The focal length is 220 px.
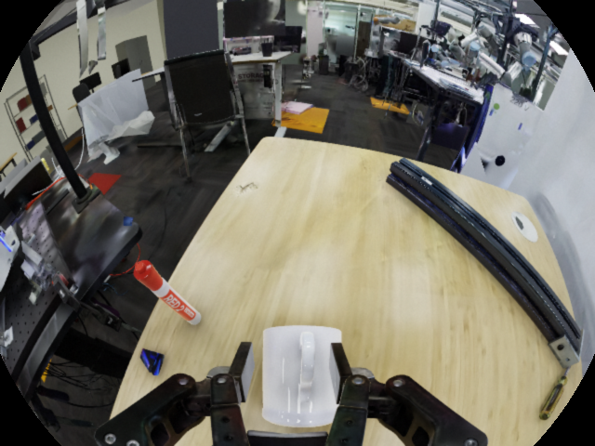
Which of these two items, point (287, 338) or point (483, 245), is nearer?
point (287, 338)

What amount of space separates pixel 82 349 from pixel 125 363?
0.17 metres

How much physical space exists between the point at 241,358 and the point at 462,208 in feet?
1.24

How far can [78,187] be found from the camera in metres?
0.34

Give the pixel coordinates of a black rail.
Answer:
[474, 240]

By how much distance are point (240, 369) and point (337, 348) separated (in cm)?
5.7

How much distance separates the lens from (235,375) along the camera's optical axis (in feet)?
0.30

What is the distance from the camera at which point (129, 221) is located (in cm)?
31.8

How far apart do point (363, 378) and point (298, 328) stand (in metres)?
0.08

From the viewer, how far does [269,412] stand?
0.422 ft

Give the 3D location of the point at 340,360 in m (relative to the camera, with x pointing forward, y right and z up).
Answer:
(0.105, 0.024, -0.075)

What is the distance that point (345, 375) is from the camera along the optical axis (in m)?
0.09

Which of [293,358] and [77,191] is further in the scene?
[77,191]

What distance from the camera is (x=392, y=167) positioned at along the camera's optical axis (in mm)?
370

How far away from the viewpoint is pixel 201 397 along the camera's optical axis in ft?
0.24

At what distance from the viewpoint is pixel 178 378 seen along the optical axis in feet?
0.25

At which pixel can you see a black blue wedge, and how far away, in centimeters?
(147, 357), 18.1 centimeters

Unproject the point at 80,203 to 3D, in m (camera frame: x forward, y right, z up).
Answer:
(0.352, -0.515, 0.047)
